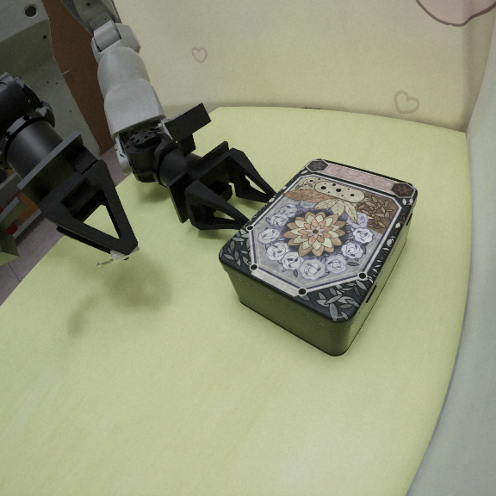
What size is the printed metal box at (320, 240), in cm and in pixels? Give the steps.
Real span ≈ 13.5 cm
Edge pixels: (261, 207), (388, 279)
Apparent span = sqrt((388 - 261)^2 + (279 - 207)^2) = 146 px
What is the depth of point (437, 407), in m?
0.171
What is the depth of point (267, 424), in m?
0.204
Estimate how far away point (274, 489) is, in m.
0.166
